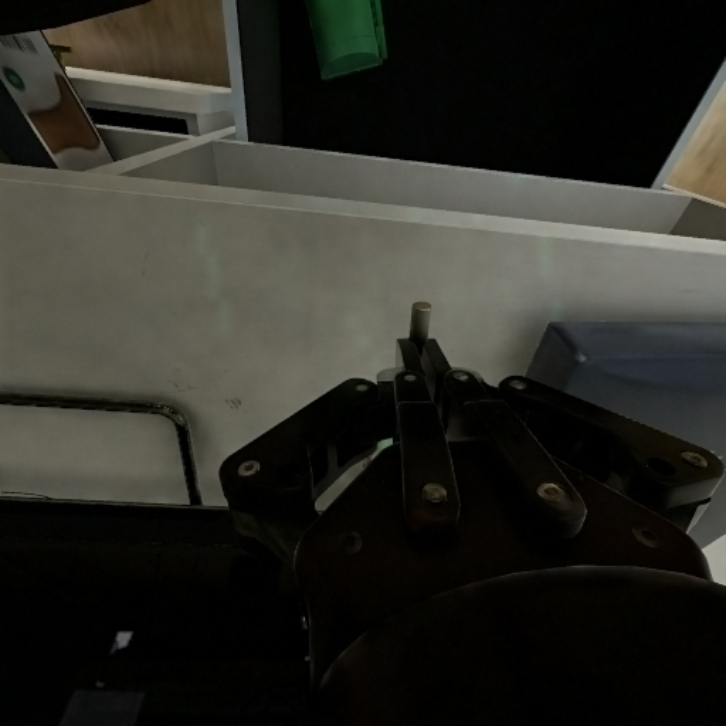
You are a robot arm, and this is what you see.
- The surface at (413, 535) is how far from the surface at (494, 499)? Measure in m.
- about 0.022 meters
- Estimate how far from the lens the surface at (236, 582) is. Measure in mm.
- about 269 millimeters
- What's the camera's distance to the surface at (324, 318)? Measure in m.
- about 0.226 meters
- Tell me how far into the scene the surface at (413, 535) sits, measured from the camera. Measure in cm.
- about 7.1 centimeters
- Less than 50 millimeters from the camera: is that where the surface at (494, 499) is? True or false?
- false
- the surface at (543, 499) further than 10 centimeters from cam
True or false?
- false
